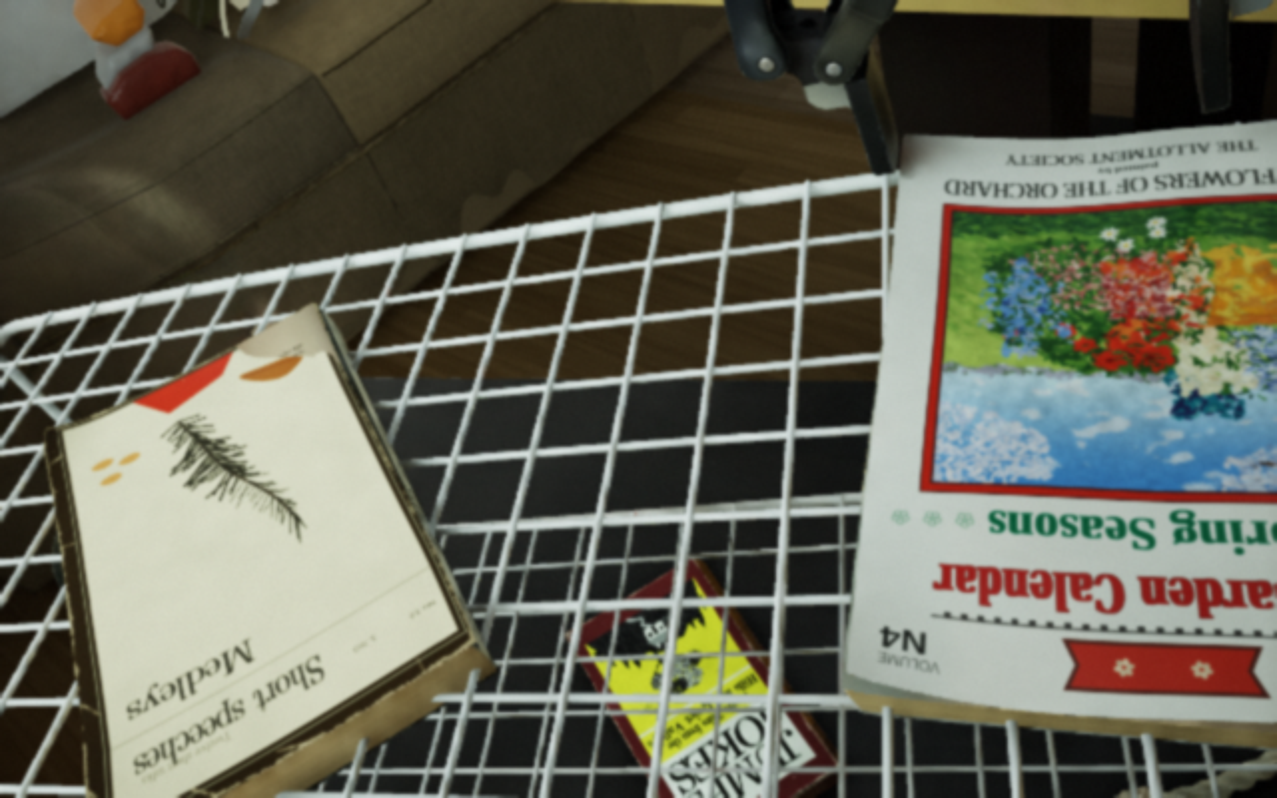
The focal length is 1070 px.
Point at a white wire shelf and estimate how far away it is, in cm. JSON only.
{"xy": [589, 224], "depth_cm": 39.4}
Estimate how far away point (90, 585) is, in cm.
32.8
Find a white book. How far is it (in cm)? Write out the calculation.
Pixel: (256, 629)
Endpoints: (74, 658), (416, 497)
Size in the image = √((416 - 74)² + (658 - 497)²) = 378 px
True size ≈ 10.9 cm
Distance from the camera = focal length · true size / size in the image = 1070 · 10.9 / 378 = 30.9 cm
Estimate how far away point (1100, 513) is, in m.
0.251
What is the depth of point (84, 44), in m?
1.715
